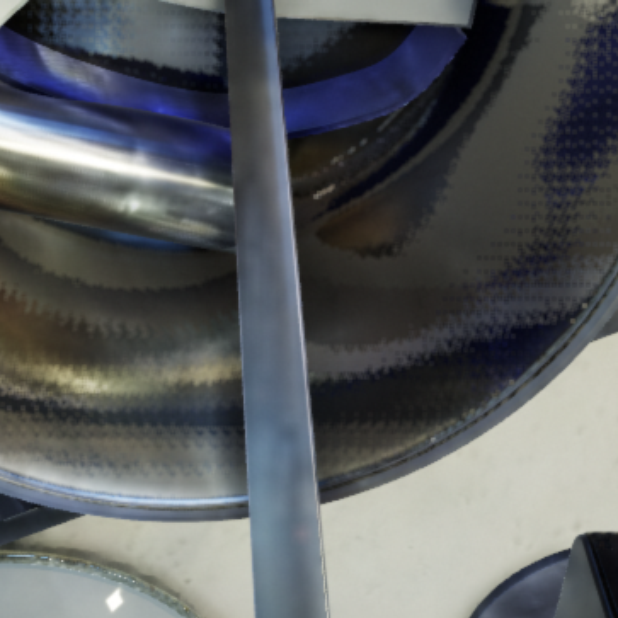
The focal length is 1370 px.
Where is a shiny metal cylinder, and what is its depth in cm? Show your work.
Position in the image: (135, 191)
Edges: (96, 227), (119, 105)
Apparent size = √((119 − 96)² + (227 − 105)²) = 124 px
Actual size ≈ 2.9 cm
Distance from the camera = focal length × actual size / apparent size = 1370 × 2.9 / 124 = 32.0 cm
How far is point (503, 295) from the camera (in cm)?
27.7
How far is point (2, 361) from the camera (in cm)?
29.9
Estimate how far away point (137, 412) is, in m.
0.300
